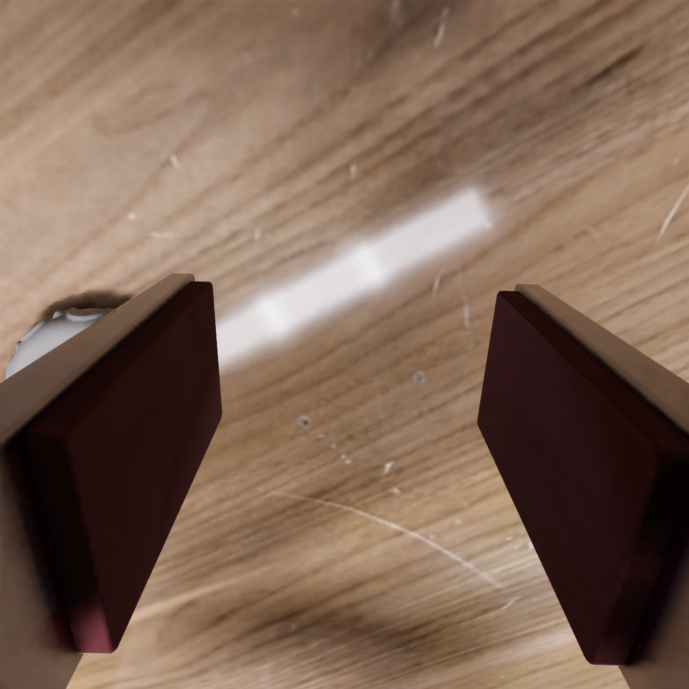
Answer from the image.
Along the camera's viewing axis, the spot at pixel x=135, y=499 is 4.7 cm out.
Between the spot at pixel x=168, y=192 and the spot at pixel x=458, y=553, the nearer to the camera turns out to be the spot at pixel x=168, y=192.
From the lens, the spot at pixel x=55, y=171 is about 14.6 cm away.
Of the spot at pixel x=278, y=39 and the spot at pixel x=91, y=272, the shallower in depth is the spot at pixel x=278, y=39.
